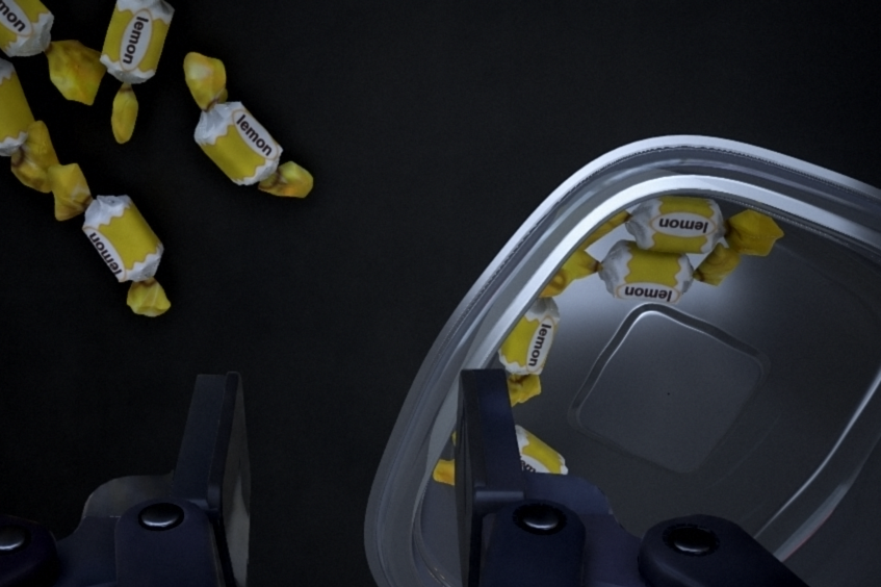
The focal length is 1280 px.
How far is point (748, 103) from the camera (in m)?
0.363
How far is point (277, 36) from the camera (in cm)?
35.3
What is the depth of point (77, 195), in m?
0.361
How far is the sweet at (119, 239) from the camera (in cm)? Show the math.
Real size ≈ 5.0 cm
Endpoints: (56, 163), (166, 296)
Size in pixels = √((166 - 56)² + (296 - 163)²) = 173 px
Depth = focal length · real size / size in pixels = 1280 · 5.0 / 173 = 37.0 cm
